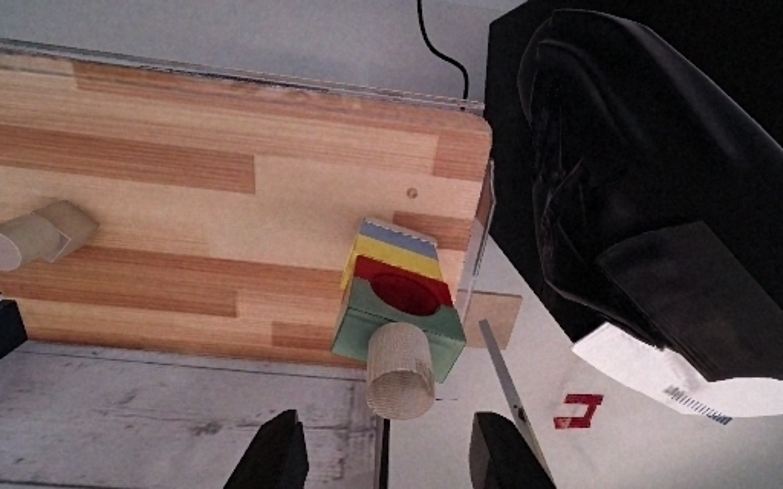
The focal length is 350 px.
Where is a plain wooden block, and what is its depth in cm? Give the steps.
Position in the image: (20, 231)
Opposite edges: (13, 218), (33, 259)
Span in pixels = √((33 - 13)² + (259 - 218)²) = 46 px
Physical span ≈ 2.9 cm
Distance = focal length · physical span / span in pixels = 350 · 2.9 / 46 = 22.1 cm
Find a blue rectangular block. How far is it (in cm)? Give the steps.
Position in the image: (399, 239)
Opposite edges: (359, 226), (437, 253)
Span in pixels = √((437 - 359)² + (253 - 226)²) = 83 px
Physical span ≈ 6.1 cm
Distance = focal length · physical span / span in pixels = 350 · 6.1 / 83 = 25.7 cm
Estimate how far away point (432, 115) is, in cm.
24.9
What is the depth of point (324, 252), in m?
0.292
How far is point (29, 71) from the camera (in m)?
0.233
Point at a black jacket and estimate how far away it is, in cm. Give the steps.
Position in the image: (638, 246)
Opposite edges: (649, 27), (649, 344)
Span in pixels = 344 - 27 = 317 px
Physical span ≈ 30.0 cm
Distance = focal length · physical span / span in pixels = 350 · 30.0 / 317 = 33.1 cm
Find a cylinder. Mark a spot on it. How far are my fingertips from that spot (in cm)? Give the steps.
Where the fingertips would meet: at (389, 438), depth ≈ 10.7 cm
Cylinder: at (386, 393), depth ≈ 13.9 cm
Forward = object depth - fingertip depth = 13.9 - 10.7 = 3.2 cm
Right of the fingertips ≈ -0.2 cm
Down from the fingertips ≈ 0.0 cm
Total distance = √(forward² + right² + down²) = √(3.2² + (-0.2)² + 0.0²) = 3.2 cm
